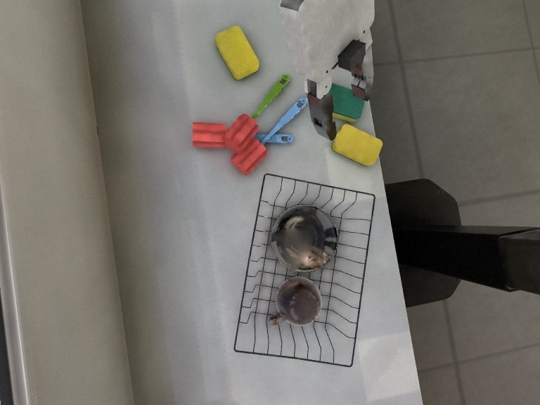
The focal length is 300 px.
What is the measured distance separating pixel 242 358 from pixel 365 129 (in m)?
0.62

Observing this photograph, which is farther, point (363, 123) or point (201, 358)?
point (363, 123)

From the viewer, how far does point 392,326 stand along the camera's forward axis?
0.72 meters

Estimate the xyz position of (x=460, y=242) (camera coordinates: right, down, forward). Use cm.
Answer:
(54.1, 11.5, 85.0)

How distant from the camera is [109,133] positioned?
683 mm

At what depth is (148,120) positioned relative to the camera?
0.69 meters

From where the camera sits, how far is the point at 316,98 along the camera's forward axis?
0.52 meters

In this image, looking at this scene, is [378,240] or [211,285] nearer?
[211,285]

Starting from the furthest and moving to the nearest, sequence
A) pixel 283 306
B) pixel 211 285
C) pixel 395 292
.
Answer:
1. pixel 395 292
2. pixel 211 285
3. pixel 283 306

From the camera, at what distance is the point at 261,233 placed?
706mm

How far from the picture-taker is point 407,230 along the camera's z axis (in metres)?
1.12

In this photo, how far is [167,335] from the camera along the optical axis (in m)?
0.67

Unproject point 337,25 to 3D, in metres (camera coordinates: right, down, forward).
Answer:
(0.099, -0.259, 0.438)

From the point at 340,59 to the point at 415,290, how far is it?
1090 millimetres

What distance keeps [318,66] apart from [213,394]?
0.70 metres

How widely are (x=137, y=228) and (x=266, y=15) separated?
60.1 centimetres

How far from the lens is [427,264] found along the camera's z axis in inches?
40.04
